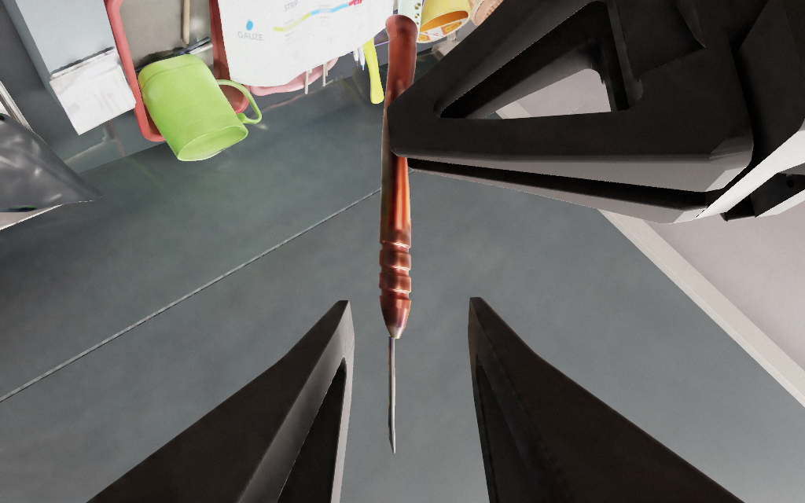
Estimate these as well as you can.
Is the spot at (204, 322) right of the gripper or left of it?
Left

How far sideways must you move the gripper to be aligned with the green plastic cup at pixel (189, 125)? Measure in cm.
Left by 22.2 centimetres

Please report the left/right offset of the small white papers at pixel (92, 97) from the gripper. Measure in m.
Left by 0.276 metres

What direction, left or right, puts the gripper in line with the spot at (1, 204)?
Left

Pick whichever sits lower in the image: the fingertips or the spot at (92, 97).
The fingertips

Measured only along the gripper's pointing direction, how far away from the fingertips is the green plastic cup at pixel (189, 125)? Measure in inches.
13.8 inches

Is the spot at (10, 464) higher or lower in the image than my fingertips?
Lower

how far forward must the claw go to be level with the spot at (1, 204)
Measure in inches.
9.5 inches

